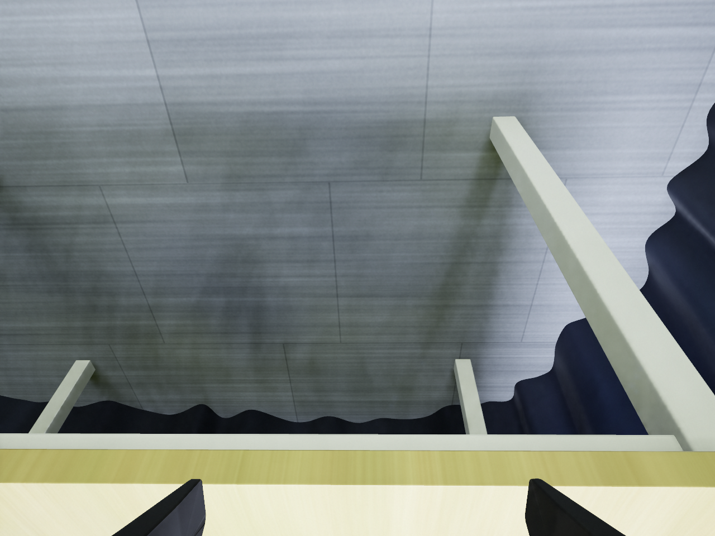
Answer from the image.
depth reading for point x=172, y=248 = 107.3 cm
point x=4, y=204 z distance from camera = 100.9 cm
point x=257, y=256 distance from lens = 108.3 cm
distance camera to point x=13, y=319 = 122.9 cm
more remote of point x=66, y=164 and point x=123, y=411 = Point x=123, y=411
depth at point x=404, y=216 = 100.8 cm
